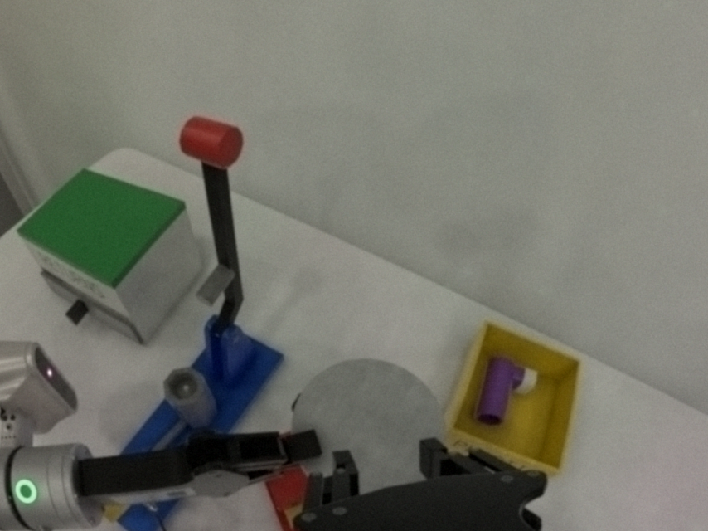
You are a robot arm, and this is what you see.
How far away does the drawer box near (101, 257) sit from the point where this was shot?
The drawer box near (101, 257) appears at a camera distance of 34.1 centimeters.
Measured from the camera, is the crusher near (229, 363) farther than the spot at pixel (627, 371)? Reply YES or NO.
NO
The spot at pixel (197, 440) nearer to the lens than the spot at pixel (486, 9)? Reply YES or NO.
YES
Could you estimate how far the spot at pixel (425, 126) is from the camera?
Seen from the camera, the spot at pixel (425, 126) lies at a depth of 37.9 centimeters.
